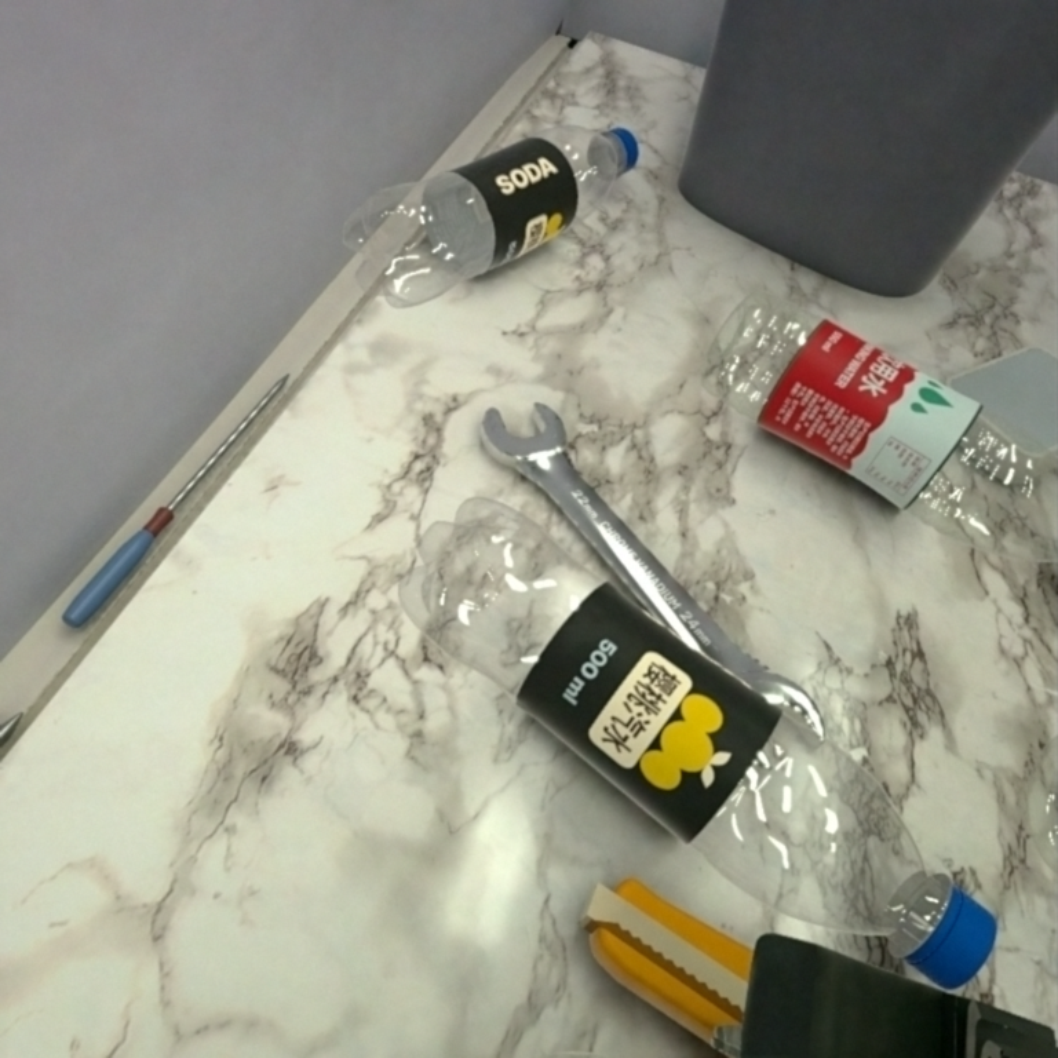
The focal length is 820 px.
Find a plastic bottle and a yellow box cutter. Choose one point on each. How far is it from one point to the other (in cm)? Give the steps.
Plastic bottle: at (971, 485), depth ~ 39.3 cm
Yellow box cutter: at (666, 963), depth ~ 26.5 cm
Gap across the image ~ 23.2 cm
Depth gap = 39.3 - 26.5 = 12.8 cm
Distance = sqrt(gap across the image**2 + depth gap**2) = sqrt(23.2**2 + 12.8**2) = 26.5 cm
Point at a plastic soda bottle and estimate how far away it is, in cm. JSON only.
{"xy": [433, 232], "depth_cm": 43.3}
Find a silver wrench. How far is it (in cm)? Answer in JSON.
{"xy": [554, 467], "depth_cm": 40.7}
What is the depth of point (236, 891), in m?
0.272
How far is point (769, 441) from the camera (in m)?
0.459
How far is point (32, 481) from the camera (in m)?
0.301
